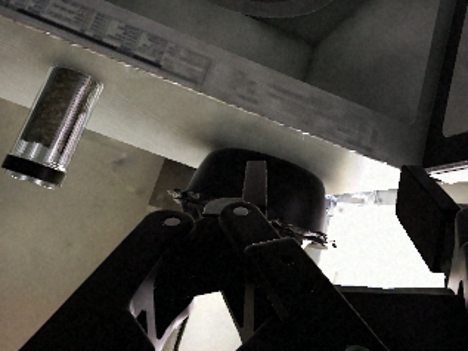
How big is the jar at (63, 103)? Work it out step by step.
Physical size ≈ 7.6 cm
Opposite edges: (38, 162), (78, 69)
Apparent size = sqrt((78 - 38)^2 + (162 - 69)^2) = 101 px
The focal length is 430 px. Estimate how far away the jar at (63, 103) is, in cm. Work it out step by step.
Distance = focal length * physical size / apparent size = 430 * 7.6 / 101 = 32.4 cm
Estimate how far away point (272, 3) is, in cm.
61.1
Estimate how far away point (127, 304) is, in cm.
8.5
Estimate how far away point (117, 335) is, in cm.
7.7
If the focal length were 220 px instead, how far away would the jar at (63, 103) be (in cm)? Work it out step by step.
Distance = focal length * physical size / apparent size = 220 * 7.6 / 101 = 16.6 cm
